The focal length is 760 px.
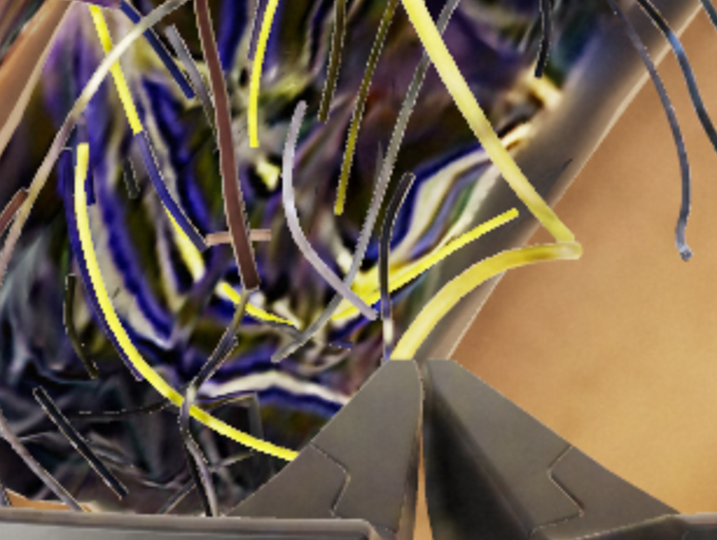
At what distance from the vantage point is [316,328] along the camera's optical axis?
7.51 inches

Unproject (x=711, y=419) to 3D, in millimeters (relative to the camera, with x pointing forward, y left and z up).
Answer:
(146, -74, -30)

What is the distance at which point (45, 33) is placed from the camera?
0.25m

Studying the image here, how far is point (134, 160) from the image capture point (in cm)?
18.5

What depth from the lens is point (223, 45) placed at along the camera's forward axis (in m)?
0.18

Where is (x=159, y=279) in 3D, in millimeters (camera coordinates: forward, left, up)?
(185, 49, -2)

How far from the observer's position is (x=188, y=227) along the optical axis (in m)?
0.16

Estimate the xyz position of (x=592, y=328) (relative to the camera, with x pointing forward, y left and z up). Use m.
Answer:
(0.210, -0.066, -0.016)

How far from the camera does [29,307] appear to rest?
0.18 m

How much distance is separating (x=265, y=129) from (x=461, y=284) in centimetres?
6.6

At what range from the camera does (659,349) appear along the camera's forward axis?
0.18 meters

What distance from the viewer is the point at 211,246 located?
188 mm

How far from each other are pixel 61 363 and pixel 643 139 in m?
0.20

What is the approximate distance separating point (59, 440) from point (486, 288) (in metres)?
0.14

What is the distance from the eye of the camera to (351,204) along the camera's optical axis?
0.20 meters
